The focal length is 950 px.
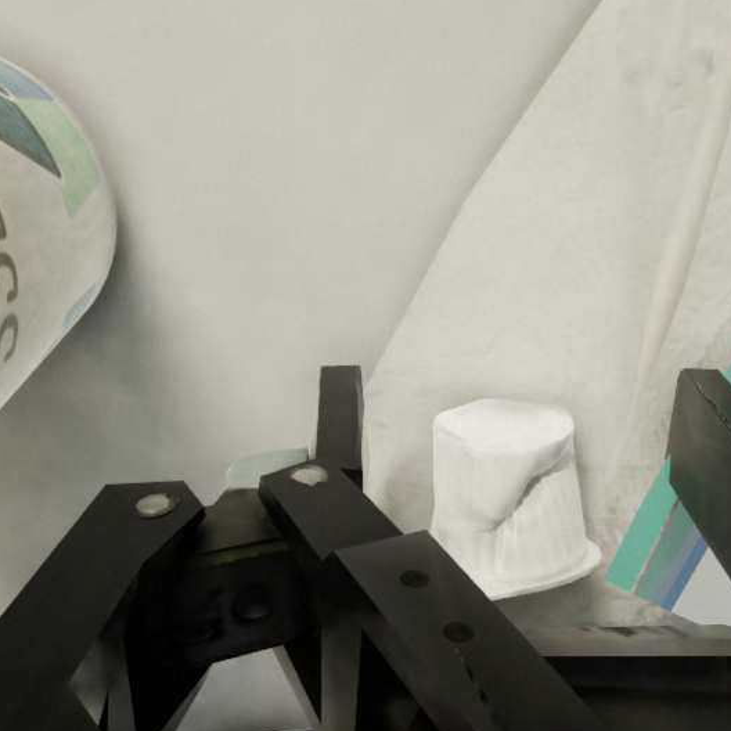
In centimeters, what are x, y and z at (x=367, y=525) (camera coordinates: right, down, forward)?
(0.0, 1.9, 11.0)

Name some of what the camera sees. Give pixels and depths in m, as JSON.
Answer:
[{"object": "small white creamer pod", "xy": [529, 542], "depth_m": 0.163}]

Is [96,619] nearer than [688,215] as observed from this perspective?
Yes

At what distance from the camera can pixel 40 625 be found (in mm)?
95

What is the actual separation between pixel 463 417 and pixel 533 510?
0.022 m

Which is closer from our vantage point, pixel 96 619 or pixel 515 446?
pixel 96 619

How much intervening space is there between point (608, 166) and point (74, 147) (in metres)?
0.093

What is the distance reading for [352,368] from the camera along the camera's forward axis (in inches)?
6.35

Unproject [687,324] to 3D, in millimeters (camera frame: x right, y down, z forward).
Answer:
(60, -8, 176)

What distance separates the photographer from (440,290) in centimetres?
18.0

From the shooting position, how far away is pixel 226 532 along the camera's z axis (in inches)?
4.65

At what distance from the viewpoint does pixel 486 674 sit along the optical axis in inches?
3.25

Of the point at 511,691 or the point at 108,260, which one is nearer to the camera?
the point at 511,691

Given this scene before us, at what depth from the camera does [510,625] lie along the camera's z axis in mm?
88

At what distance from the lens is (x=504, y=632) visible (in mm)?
87

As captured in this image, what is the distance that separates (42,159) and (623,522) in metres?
0.125

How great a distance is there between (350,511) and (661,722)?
4.2cm

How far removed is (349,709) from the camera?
4.00 inches
